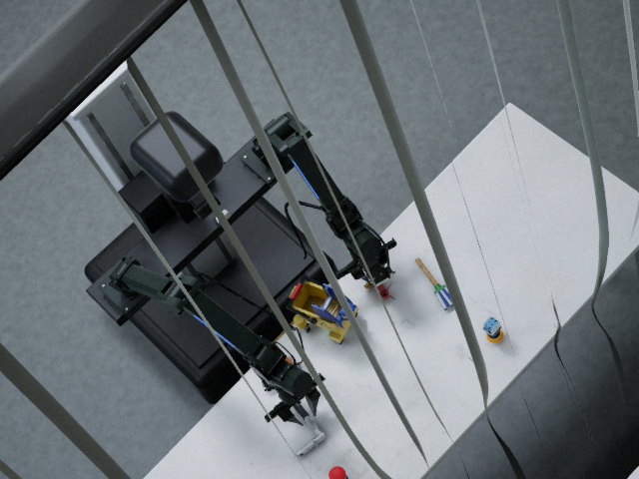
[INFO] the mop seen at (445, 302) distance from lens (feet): 14.5
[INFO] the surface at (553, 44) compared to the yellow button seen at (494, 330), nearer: yellow button seen at (494, 330)
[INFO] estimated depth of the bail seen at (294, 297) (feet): 14.4
